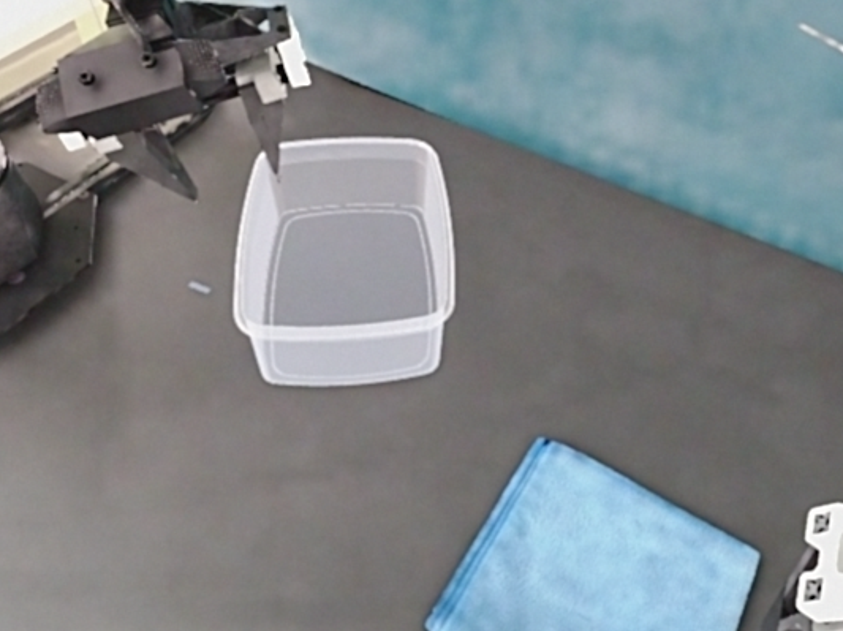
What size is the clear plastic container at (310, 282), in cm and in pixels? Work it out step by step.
Physical span ≈ 15.5 cm
Edges: (237, 262), (453, 262)
Span in pixels = 453 - 237 = 216 px
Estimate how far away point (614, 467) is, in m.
0.542
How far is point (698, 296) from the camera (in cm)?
66.2
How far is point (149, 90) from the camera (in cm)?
37.0
